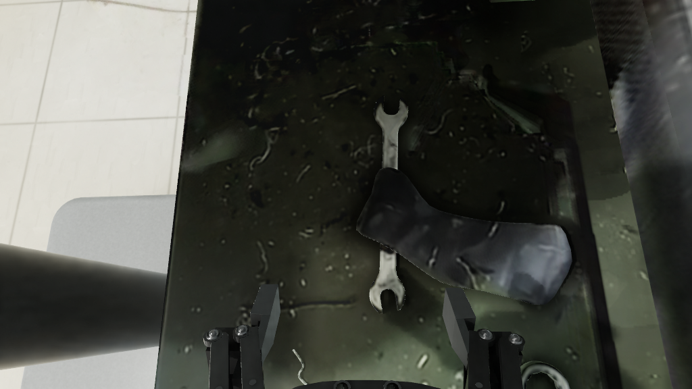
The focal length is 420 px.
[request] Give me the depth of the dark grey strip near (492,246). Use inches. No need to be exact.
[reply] 10in
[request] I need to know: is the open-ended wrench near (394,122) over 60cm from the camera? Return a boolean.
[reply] false
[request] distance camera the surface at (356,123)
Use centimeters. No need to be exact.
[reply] 30cm
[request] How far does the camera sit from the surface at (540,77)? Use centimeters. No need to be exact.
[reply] 30cm
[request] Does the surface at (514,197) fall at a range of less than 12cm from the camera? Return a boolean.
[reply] false
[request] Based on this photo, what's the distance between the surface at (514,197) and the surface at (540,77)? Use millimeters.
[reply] 94mm
